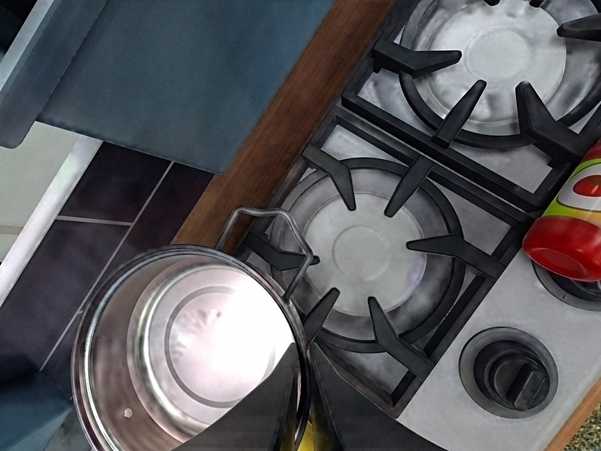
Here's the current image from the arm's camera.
depth from camera for the stove knob @ (504, 361)
I need it in centimetres. Reply in plain English. 15.4 cm from the camera.
In this picture, how far from the camera is pixel (438, 206)? I need it in centimetres. Reply in plain English. It's roughly 16.6 cm from the lens.
Check whether the distance from the camera to pixel (595, 14) exceeds 10 cm. Return a boolean. True
How far into the scene is pixel (42, 252), counting from the camera? I need it in centimetres. Reply in plain English. 13.7 cm or so.
camera to pixel (486, 11) distance pls
I need it in centimetres. Reply in plain English. 17.4 cm, roughly.
What's the range from the camera to pixel (359, 262)? I need it in centimetres. Reply in plain English. About 17.8 cm.
